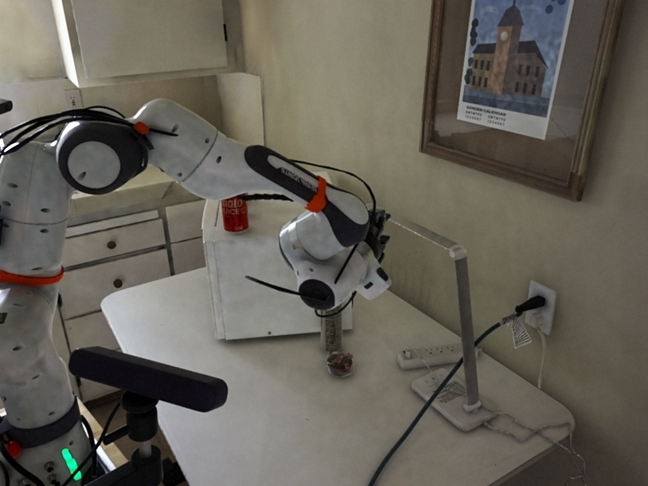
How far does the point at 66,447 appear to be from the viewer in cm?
99.2

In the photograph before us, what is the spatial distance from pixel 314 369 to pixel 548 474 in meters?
0.632

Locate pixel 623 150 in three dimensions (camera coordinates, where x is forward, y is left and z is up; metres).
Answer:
(1.026, -0.557, 0.171)

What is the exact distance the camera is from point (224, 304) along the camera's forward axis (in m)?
1.456

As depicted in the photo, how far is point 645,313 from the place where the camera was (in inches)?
41.70

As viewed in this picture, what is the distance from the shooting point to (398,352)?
141.1 cm

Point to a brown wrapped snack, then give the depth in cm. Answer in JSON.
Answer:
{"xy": [336, 361], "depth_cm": 136.5}

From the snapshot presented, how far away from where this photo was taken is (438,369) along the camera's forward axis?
4.479ft

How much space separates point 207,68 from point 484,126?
1432mm

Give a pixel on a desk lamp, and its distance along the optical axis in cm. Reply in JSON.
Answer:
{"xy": [464, 414], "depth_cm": 121.8}

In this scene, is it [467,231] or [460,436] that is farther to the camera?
[467,231]

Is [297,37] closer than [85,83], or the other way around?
[297,37]

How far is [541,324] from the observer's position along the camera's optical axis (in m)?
1.253

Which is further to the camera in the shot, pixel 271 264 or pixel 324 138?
pixel 324 138

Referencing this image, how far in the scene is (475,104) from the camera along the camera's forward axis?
127.9cm

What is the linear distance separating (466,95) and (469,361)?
0.612 m

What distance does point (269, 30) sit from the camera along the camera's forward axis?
6.943 feet

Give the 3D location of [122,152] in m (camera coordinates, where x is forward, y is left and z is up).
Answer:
(0.781, 0.285, 0.128)

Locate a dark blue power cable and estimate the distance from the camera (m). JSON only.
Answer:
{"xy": [404, 436], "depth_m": 1.144}

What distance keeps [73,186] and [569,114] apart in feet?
2.986
